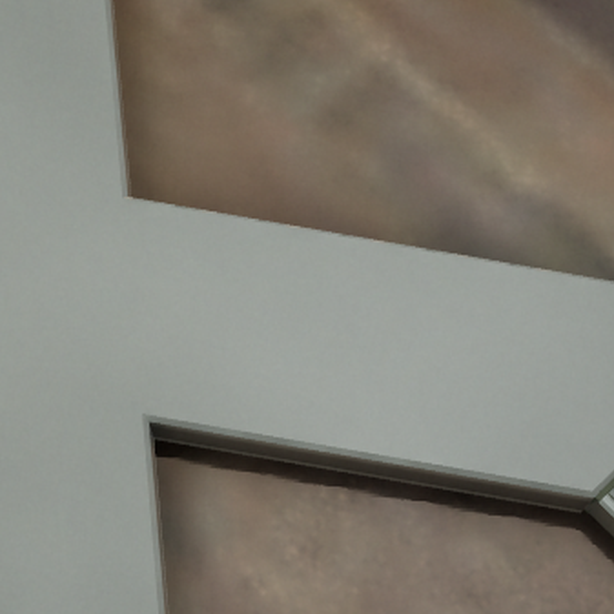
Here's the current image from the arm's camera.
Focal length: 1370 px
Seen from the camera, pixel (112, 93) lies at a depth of 7.9 in.
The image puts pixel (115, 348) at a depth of 7.3 in.
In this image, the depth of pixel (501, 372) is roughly 7.3 in.
